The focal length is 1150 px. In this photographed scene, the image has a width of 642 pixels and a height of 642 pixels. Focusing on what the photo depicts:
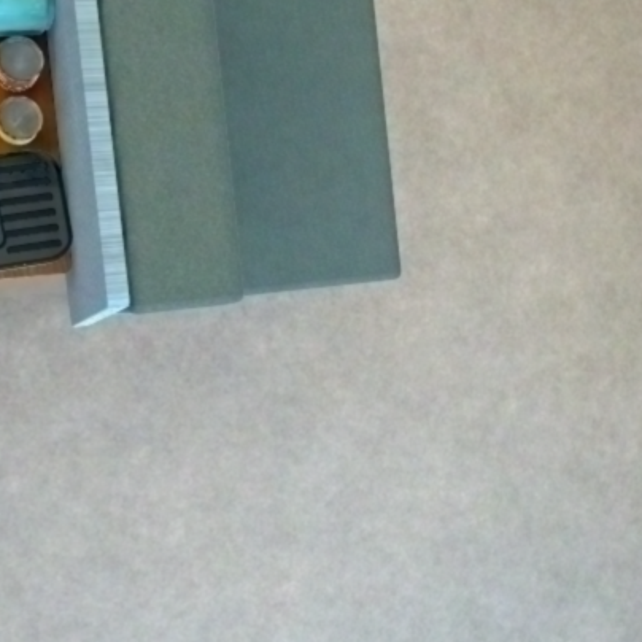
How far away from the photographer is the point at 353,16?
7.435 ft

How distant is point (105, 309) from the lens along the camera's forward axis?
156.3 cm

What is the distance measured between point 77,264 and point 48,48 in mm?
347

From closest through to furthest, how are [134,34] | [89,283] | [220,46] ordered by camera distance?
[134,34]
[89,283]
[220,46]

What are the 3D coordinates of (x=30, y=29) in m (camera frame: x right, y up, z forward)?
(-0.433, 0.436, 1.735)

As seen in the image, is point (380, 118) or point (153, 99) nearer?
point (153, 99)

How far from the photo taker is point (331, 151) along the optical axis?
88.73 inches

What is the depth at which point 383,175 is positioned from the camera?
2290 mm

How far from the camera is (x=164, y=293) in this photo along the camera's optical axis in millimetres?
1575

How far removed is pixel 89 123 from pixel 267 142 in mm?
717

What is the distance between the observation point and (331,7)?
7.385 feet

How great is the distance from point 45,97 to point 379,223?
29.08 inches

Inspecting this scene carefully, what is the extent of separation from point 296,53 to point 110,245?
839 mm

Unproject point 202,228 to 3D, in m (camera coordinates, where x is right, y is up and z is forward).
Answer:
(-0.163, 0.128, 1.591)

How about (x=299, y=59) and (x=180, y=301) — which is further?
(x=299, y=59)

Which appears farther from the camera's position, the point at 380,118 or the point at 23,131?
the point at 380,118

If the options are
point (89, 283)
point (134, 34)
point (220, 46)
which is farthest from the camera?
point (220, 46)

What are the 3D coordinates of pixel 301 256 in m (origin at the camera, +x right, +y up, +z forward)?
(-0.039, 0.125, 2.236)

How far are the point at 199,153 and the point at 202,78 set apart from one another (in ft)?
0.339

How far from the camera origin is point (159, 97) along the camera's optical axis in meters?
1.570

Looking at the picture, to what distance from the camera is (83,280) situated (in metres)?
1.739

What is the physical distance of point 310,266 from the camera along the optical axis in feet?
7.357

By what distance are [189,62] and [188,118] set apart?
7.6cm
